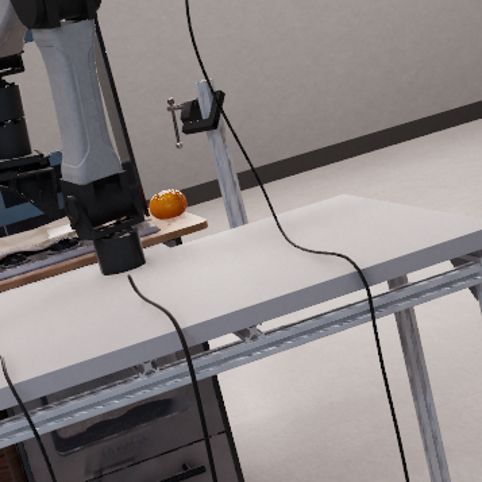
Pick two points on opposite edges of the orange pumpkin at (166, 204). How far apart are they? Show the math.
True size ~ 6.3 cm
Endpoints: (149, 209), (186, 200)
Apparent size = sqrt((186 - 149)**2 + (209 - 200)**2) = 38 px
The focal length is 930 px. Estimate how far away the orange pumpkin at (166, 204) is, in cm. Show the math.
Depth = focal length * true size / apparent size = 930 * 6.3 / 38 = 154.2 cm
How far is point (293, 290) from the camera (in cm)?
90.2
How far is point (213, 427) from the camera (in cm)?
155.4
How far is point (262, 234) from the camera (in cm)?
118.9
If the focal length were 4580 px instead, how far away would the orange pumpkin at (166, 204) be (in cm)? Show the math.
Depth = focal length * true size / apparent size = 4580 * 6.3 / 38 = 759.3 cm
